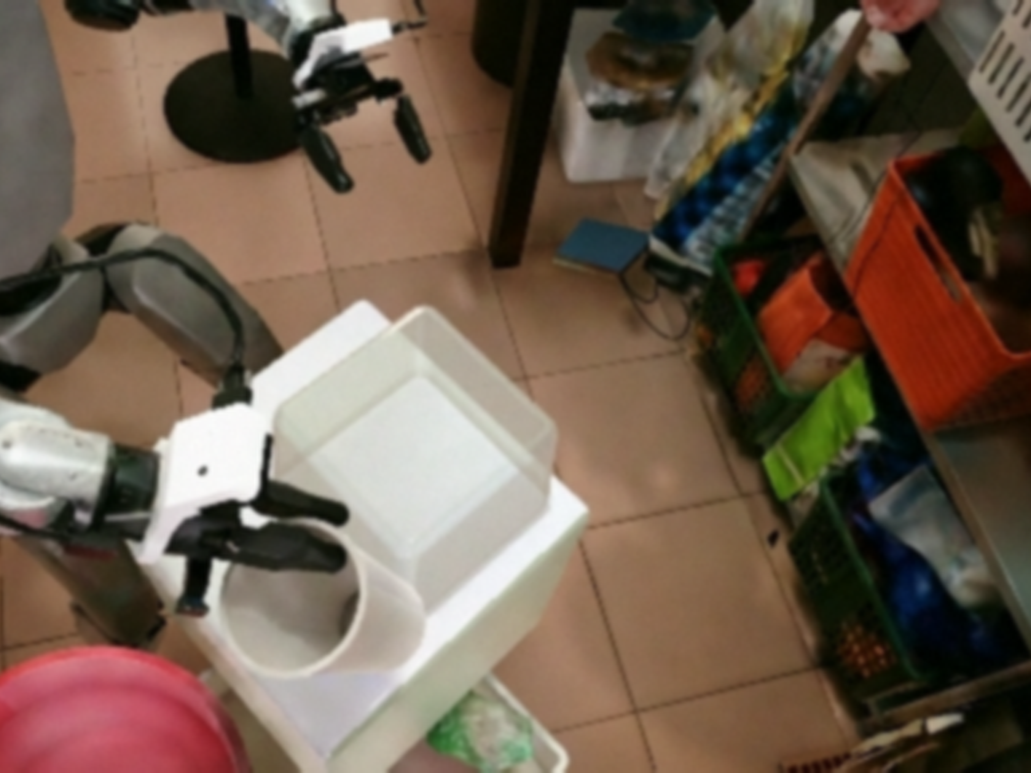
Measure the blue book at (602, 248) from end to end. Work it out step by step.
True size ≈ 14.1 cm
Edges: (566, 239), (638, 257)
Size in the image = √((638 - 566)² + (257 - 239)²) = 74 px
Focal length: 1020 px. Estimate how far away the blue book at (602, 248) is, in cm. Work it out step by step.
Depth = focal length × true size / size in the image = 1020 × 14.1 / 74 = 194.4 cm
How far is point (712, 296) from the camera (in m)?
1.712
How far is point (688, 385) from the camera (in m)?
1.844
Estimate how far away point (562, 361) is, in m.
1.849
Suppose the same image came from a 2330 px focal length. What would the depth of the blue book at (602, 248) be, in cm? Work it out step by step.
Depth = focal length × true size / size in the image = 2330 × 14.1 / 74 = 444.0 cm
